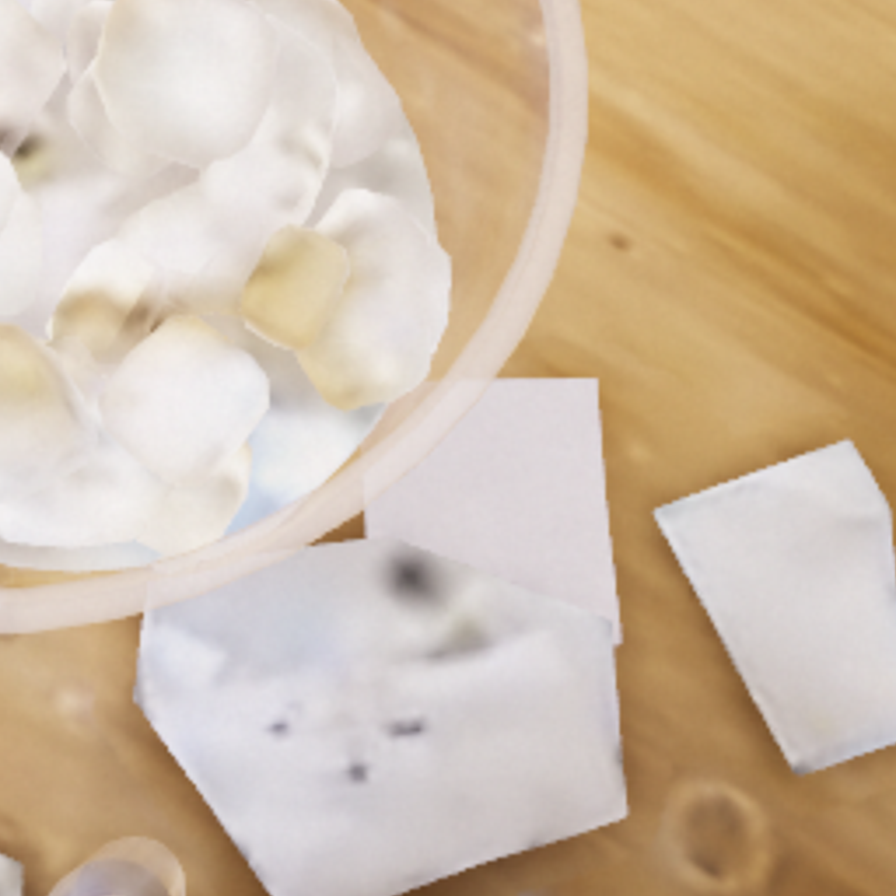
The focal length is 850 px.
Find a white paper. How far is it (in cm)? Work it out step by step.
Position in the image: (799, 596)
Endpoints: (757, 472), (860, 755)
Apparent span = sqrt((860 - 757)^2 + (755 - 472)^2) = 301 px
Real span: about 6.3 cm
Distance = focal length * real span / apparent span = 850 * 6.3 / 301 = 17.8 cm
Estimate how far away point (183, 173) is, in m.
0.095
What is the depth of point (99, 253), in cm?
8.6
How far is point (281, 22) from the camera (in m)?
0.087
